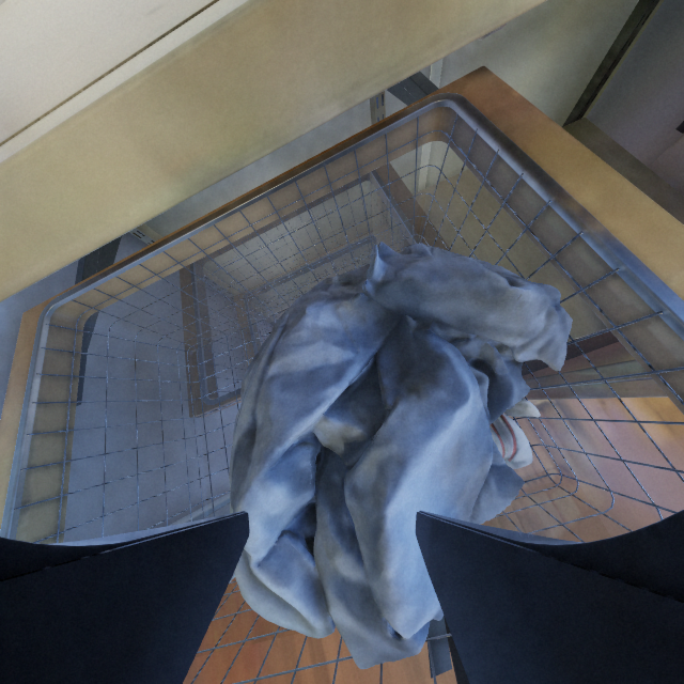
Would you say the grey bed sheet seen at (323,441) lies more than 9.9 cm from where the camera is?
Yes
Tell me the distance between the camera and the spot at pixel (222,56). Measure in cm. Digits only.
6.7
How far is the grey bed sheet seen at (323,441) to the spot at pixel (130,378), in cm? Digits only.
32.3
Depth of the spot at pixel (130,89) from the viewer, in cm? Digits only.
6.7
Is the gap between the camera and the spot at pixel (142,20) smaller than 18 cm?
Yes
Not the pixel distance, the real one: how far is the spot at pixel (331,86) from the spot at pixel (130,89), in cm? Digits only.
6.6
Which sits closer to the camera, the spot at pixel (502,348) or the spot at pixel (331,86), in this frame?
spot at pixel (331,86)
